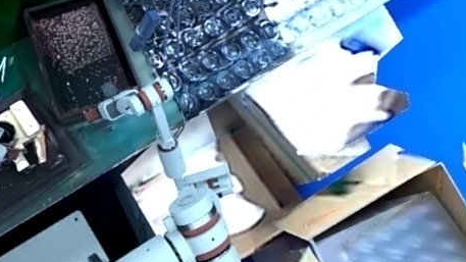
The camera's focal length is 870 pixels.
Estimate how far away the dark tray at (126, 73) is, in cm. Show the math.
Real size ≈ 22.8 cm
Edge pixels: (39, 65), (122, 38)
Size in the image = √((122 − 39)² + (65 − 38)²) = 87 px
Distance = focal length × real size / size in the image = 870 × 22.8 / 87 = 228.0 cm
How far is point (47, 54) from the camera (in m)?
2.36
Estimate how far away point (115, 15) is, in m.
2.45
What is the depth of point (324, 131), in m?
2.56
